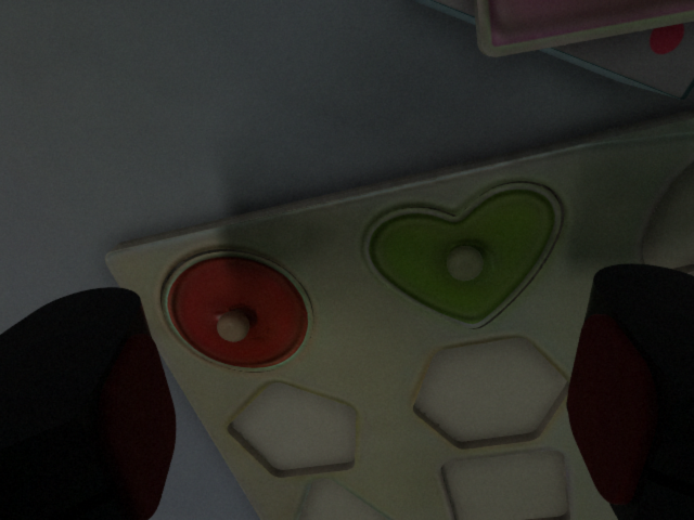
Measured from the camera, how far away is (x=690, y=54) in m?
0.112

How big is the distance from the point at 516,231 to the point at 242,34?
117mm

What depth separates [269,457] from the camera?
0.243 meters

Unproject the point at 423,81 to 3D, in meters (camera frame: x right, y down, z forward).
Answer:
(0.026, -0.060, 0.153)

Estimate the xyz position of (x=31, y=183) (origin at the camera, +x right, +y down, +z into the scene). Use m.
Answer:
(-0.123, -0.030, 0.178)

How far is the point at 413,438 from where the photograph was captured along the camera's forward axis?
0.223 metres

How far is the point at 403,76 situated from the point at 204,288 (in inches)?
4.42

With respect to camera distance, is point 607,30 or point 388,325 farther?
point 388,325

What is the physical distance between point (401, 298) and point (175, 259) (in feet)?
0.301

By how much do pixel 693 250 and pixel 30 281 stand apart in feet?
0.894

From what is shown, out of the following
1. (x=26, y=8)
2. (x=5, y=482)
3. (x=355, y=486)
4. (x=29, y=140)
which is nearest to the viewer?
(x=5, y=482)

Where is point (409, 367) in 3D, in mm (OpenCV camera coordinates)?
(28, 48, 201)

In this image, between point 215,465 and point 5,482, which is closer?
point 5,482

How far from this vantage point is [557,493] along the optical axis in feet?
0.802

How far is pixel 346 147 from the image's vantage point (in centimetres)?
16.5

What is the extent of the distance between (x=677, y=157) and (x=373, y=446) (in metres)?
0.177

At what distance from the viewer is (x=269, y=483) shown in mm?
246

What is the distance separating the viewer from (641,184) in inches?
6.16

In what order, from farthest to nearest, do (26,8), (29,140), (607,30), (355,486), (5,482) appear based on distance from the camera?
1. (355,486)
2. (29,140)
3. (26,8)
4. (607,30)
5. (5,482)

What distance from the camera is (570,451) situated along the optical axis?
221 mm

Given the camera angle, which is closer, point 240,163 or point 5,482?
point 5,482

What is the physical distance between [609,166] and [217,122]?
137 mm

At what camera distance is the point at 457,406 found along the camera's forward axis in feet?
0.714
